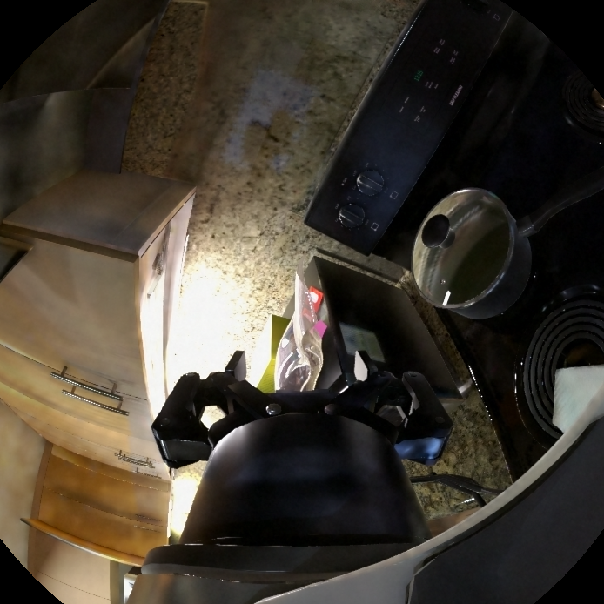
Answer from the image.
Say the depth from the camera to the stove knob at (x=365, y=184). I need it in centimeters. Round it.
roughly 40 cm
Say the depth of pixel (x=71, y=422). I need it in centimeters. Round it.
roughly 67 cm
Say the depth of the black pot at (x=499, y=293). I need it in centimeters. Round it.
roughly 28 cm
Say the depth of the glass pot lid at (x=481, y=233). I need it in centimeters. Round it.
roughly 28 cm
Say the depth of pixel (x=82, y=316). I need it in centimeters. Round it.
roughly 31 cm
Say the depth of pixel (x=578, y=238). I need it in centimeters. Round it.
roughly 21 cm
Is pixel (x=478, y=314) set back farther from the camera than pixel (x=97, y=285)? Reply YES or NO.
YES
